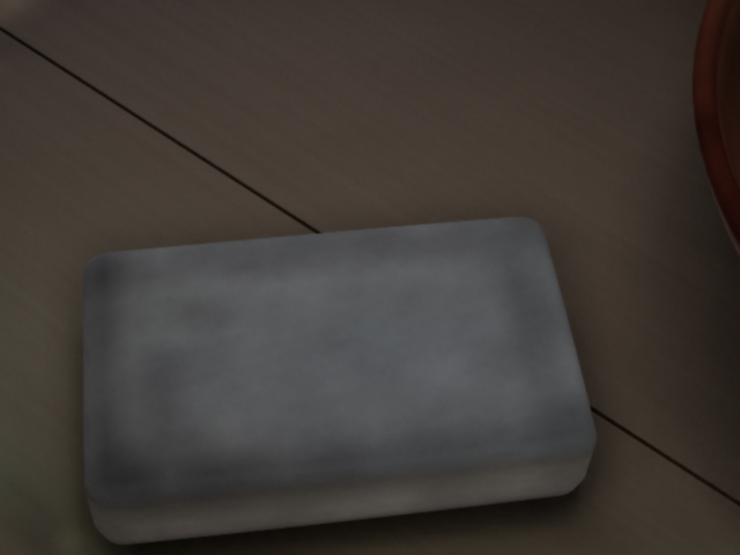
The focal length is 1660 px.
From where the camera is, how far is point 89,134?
0.40 m

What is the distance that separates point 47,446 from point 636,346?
0.13 meters

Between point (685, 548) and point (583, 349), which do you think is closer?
point (685, 548)

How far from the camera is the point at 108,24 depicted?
16.62 inches

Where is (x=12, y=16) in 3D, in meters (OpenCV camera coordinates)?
(-0.091, -0.066, 0.424)

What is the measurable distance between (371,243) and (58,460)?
0.08 meters

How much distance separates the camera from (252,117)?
1.317 feet

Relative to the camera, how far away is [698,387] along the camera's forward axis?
0.35 m

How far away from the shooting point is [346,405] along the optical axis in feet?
1.05

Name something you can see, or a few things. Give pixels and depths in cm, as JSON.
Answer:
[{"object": "white rectangular block", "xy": [472, 371], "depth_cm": 32.7}]

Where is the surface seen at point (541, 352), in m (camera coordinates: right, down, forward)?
(0.034, 0.015, 0.330)

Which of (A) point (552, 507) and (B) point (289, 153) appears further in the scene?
(B) point (289, 153)

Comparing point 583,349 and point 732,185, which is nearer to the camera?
point 732,185

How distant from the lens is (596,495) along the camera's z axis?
1.092ft

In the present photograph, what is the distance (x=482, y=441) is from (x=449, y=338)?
2.5cm

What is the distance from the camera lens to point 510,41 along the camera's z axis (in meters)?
0.42

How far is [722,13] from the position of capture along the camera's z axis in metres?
0.35

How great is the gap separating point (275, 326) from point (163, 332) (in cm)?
2.2
